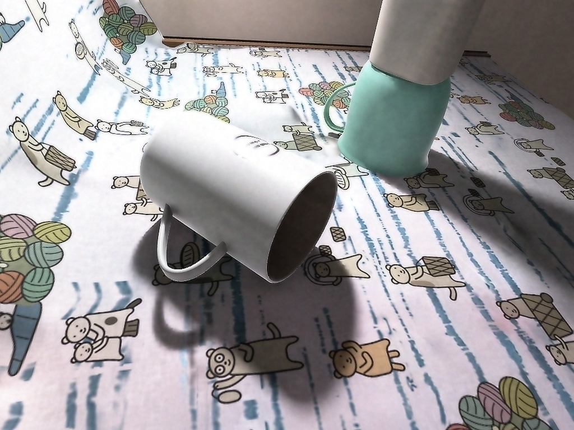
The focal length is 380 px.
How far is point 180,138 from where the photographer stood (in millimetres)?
241

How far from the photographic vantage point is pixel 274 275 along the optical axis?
251 millimetres

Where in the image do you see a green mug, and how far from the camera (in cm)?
(400, 116), 31.9 cm

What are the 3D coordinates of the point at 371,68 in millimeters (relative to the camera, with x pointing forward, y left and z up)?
(324, -72, 124)

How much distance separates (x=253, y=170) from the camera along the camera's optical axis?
0.720 feet

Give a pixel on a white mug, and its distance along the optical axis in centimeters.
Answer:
(255, 202), 21.2 centimeters

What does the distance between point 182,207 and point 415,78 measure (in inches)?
8.06

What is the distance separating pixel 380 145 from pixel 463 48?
99 mm

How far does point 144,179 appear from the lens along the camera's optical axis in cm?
25.3

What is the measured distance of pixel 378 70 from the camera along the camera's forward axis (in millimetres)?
318

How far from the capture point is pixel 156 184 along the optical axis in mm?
248

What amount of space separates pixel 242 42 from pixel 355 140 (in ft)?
1.024

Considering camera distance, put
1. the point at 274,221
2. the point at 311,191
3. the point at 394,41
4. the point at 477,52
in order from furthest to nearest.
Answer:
1. the point at 477,52
2. the point at 394,41
3. the point at 311,191
4. the point at 274,221

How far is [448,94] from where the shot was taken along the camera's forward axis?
0.322 m

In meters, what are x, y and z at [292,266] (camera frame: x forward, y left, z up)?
(0.267, -0.004, -0.036)

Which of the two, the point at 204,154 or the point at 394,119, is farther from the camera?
the point at 394,119

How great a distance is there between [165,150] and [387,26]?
0.194 meters

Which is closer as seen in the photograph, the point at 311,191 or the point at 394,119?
the point at 311,191

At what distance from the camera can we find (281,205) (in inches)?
8.11
